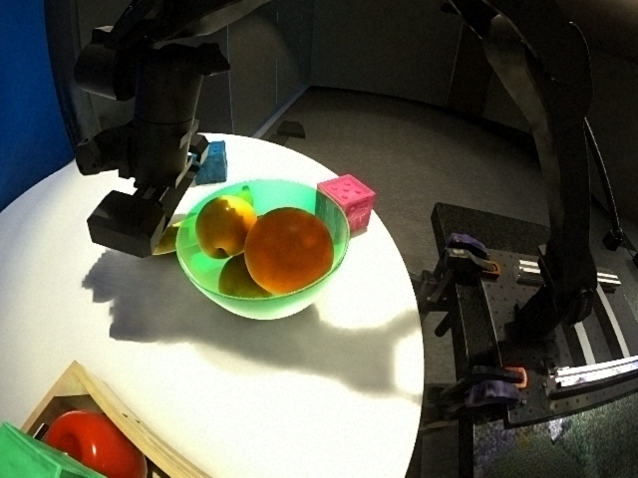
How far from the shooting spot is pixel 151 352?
21.4 centimetres

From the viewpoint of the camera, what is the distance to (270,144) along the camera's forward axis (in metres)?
0.55

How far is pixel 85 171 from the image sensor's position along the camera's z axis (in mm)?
182

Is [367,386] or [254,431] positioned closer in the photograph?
[254,431]

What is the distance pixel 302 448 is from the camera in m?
0.17

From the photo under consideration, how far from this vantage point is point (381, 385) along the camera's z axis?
0.21m

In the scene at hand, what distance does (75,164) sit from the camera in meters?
0.50

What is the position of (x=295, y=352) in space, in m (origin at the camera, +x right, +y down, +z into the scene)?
(-0.021, 0.101, 0.233)

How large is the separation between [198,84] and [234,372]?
24.4 cm

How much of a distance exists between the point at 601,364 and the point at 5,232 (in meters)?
1.08

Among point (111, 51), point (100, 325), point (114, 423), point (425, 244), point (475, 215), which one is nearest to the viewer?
point (114, 423)

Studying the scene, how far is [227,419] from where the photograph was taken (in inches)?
7.13

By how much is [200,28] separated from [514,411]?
486 millimetres

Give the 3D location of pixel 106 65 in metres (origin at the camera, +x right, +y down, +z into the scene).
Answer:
(-0.174, -0.142, 0.147)

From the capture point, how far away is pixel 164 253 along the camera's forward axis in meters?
0.30

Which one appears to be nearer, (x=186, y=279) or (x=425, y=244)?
(x=186, y=279)

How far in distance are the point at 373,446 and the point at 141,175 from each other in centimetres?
30.2
